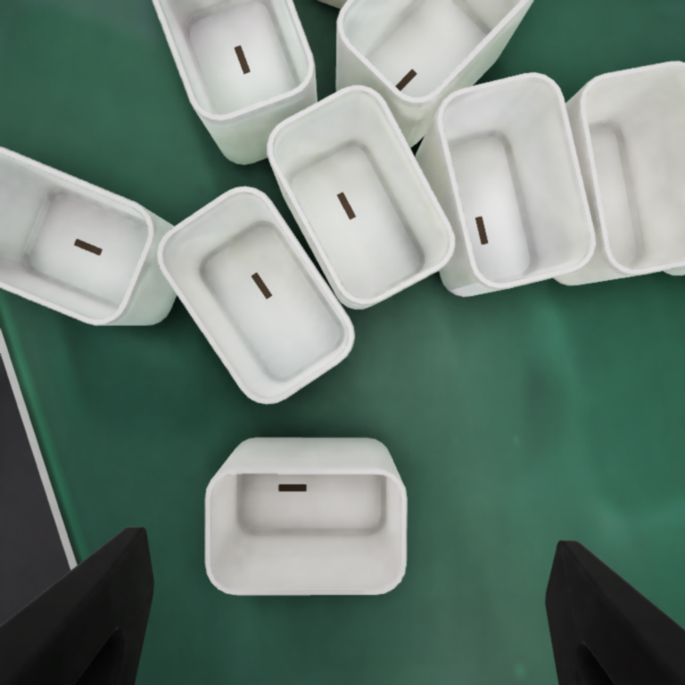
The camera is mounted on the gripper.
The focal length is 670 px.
**depth from camera for the white plastic container at pixel (254,521)**
Looks like 7.5 inches.

**Which of these two is further from the camera: the point at (546,604), the point at (87,534)?**
The point at (87,534), I'd say.

**Is the point at (243,165) less than 4.3 inches away from where the picture was taken? True or false?**
False

